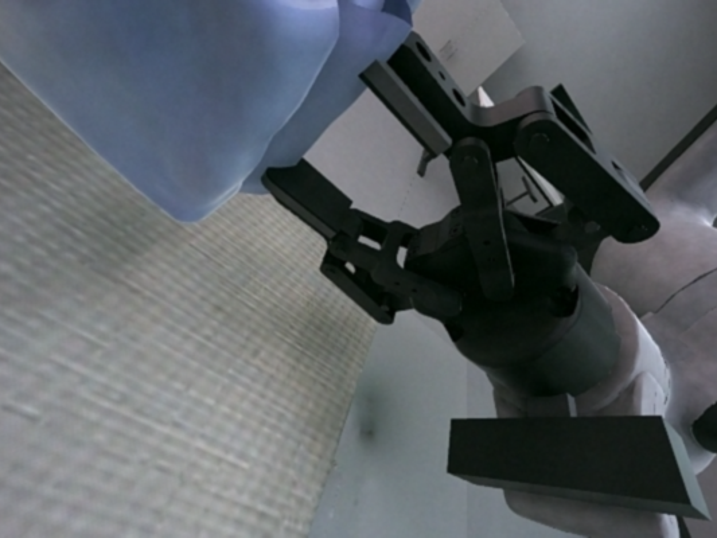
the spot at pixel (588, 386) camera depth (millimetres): 130
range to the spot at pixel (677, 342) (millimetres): 158
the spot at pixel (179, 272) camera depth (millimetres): 237
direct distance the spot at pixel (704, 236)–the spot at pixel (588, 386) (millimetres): 152
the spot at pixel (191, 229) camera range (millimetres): 259
